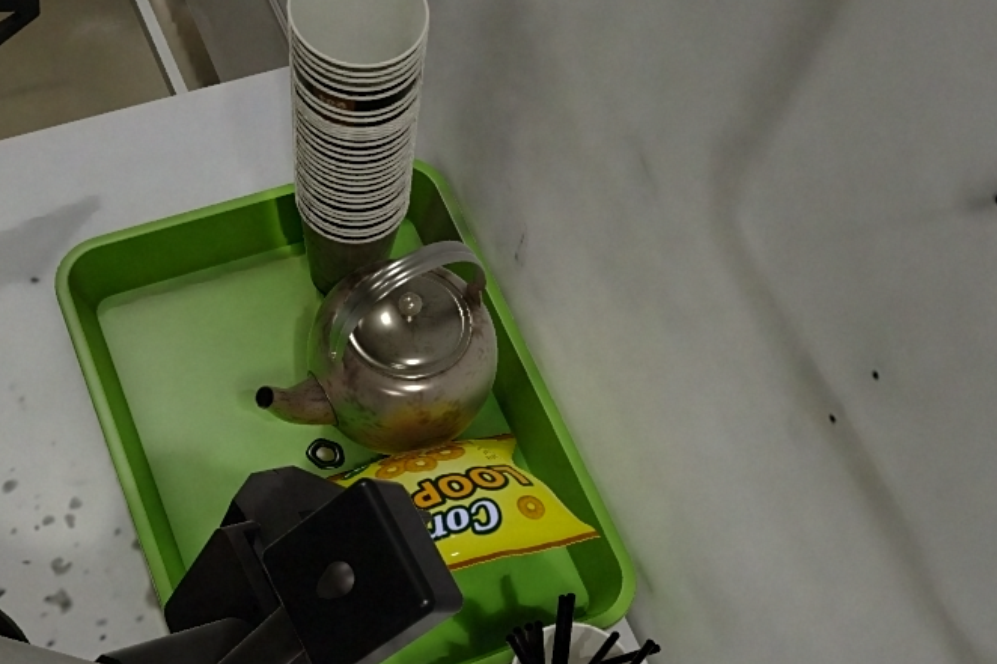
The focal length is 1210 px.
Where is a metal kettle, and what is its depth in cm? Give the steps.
Position in the image: (338, 401)
Edge pixels: (324, 298), (480, 411)
Size in the image = √((480 - 324)² + (411 - 298)²) = 193 px
Real size ≈ 11.9 cm
Depth = focal length · real size / size in the image = 1210 · 11.9 / 193 = 74.6 cm
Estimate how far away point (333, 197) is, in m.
0.71
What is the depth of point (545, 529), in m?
0.69
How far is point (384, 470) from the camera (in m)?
0.73
